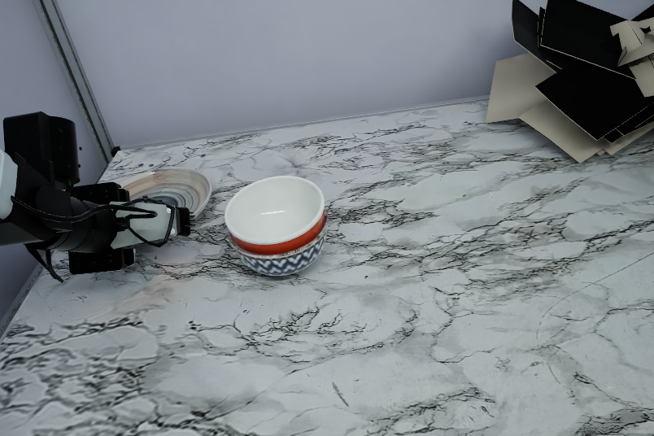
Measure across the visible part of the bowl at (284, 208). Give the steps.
True size ≈ 11.6 cm
Edges: (224, 215), (323, 215)
Apparent size = 323 - 224 = 99 px
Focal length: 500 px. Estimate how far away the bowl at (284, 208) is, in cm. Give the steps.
Distance from the camera = focal length · true size / apparent size = 500 · 11.6 / 99 = 58.6 cm
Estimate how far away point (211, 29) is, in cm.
88.1
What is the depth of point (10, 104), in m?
0.767
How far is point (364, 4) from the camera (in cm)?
83.5
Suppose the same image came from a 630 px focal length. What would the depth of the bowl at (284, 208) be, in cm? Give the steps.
Distance from the camera = focal length · true size / apparent size = 630 · 11.6 / 99 = 73.8 cm
